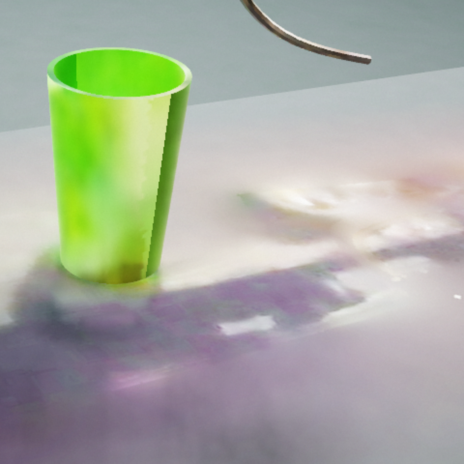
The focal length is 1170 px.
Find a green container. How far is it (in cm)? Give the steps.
Position in the image: (128, 192)
Edge pixels: (119, 47), (119, 283)
Apparent size = 283 − 47 = 236 px
Real size ≈ 15.0 cm
Depth = focal length × real size ÷ apparent size = 1170 × 15.0 ÷ 236 = 74.4 cm
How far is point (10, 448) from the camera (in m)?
0.595
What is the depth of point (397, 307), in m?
0.734
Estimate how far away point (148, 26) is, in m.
1.973
